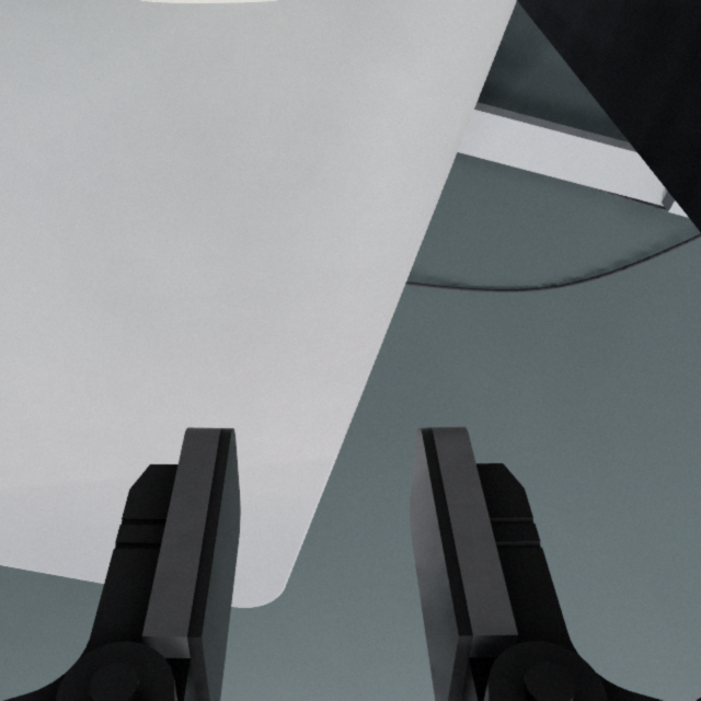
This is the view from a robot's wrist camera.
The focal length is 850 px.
fingertips to the spot at (98, 150) along approach axis (cm) = 25.5
left/right shift for the spot at (98, 150) (cm; positive means right) = -9.4
